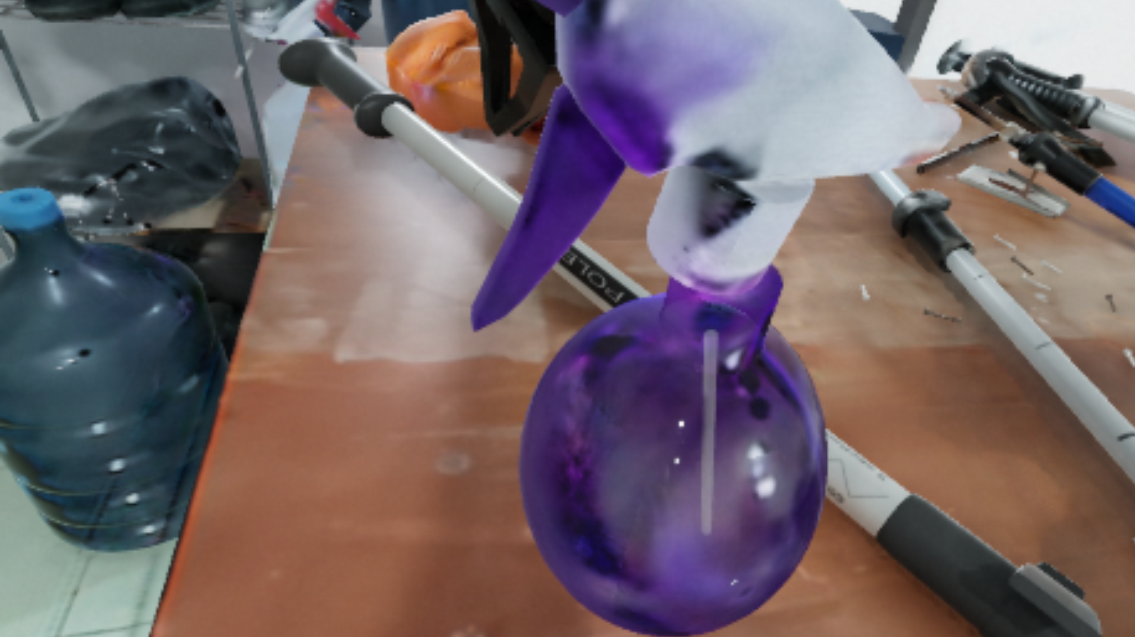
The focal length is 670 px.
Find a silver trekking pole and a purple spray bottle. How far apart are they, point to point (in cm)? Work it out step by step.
Silver trekking pole: pixel (1056, 613), depth ≈ 16.5 cm
Purple spray bottle: pixel (697, 437), depth ≈ 15.1 cm
Difference across the image ≈ 10.1 cm
Depth difference = 16.5 − 15.1 = 1.4 cm
Straight-line distance = √(difference across the image² + depth difference²) = √(10.1² + 1.4²) = 10.2 cm
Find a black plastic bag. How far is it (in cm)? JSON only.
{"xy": [162, 137], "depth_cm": 100.2}
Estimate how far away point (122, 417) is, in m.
0.855
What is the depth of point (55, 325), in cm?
79.3
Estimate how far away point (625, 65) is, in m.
0.105
